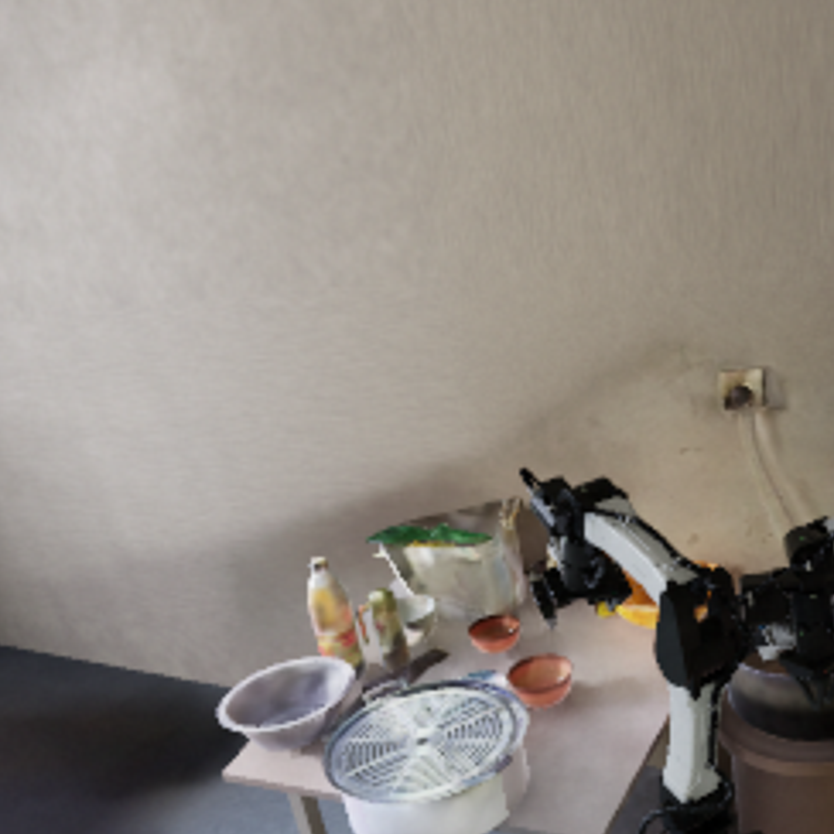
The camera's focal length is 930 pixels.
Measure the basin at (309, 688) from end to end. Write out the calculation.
Physical size ≈ 24.2 cm
Opposite edges: (225, 726), (351, 685)
Size in pixels = √((351 - 225)² + (726 - 685)²) = 133 px
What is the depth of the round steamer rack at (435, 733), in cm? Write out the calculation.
Physical size ≈ 29.6 cm
Opposite edges: (332, 766), (512, 721)
Size in pixels = √((512 - 332)² + (766 - 721)²) = 186 px
Distance = focal length × physical size / size in pixels = 930 × 29.6 / 186 = 148.0 cm
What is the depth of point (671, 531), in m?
2.07
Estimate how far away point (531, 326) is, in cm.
205.0
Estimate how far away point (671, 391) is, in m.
1.95
